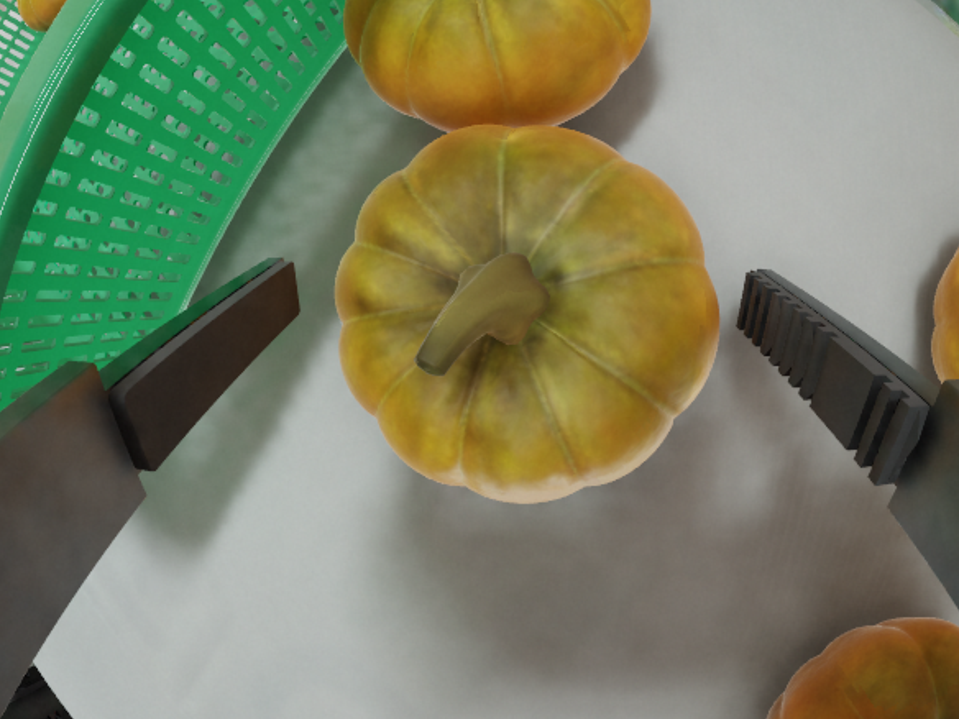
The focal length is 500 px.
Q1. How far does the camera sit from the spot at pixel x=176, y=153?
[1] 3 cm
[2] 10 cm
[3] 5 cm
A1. [2]

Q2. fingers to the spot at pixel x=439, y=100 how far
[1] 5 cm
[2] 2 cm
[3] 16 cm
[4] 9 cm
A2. [1]

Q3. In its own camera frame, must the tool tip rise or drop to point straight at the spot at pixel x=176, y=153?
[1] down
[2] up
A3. [2]

